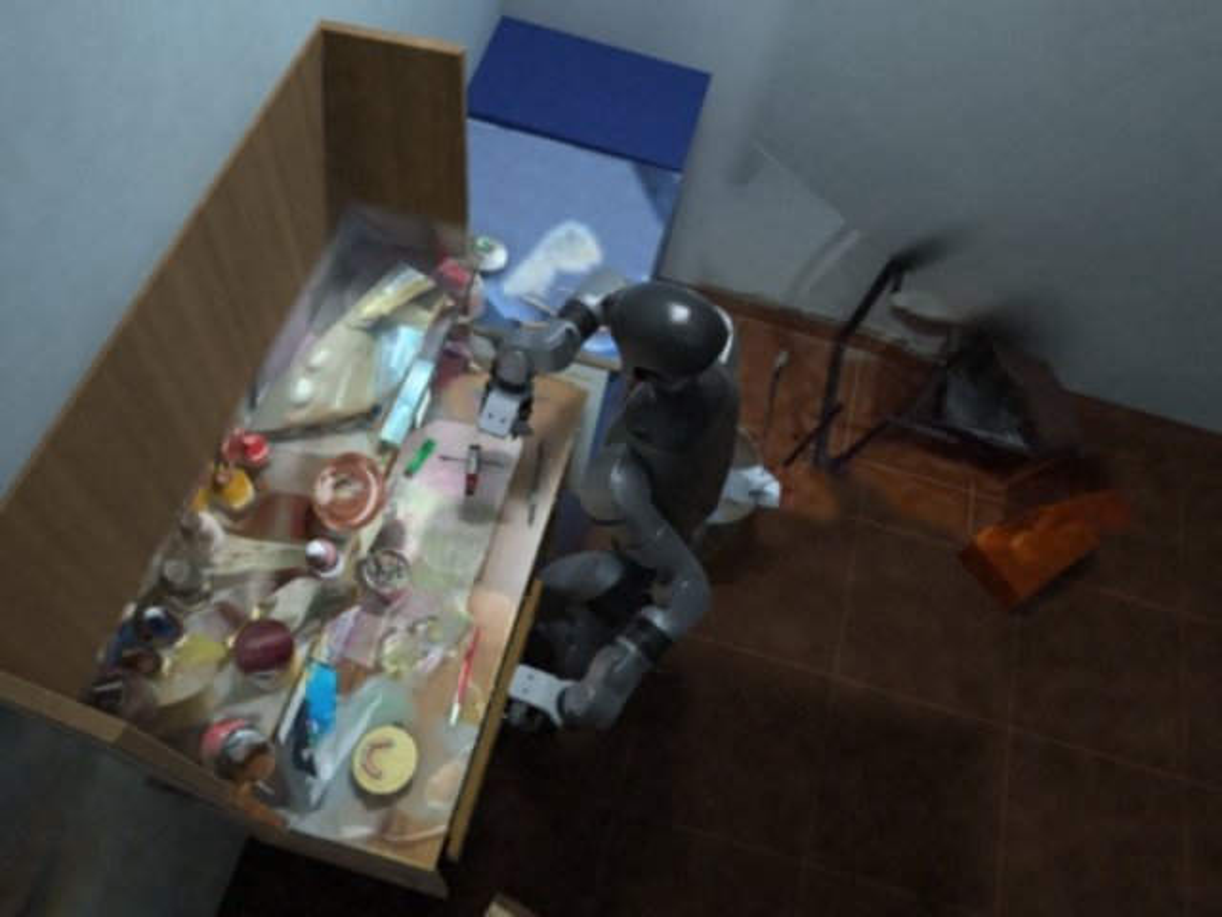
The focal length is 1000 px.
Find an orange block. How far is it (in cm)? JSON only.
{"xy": [1012, 556], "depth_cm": 240.3}
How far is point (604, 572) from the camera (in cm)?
162.9
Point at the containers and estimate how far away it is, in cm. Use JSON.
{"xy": [126, 681], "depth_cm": 107.9}
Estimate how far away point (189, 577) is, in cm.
114.1
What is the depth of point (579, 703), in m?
1.331
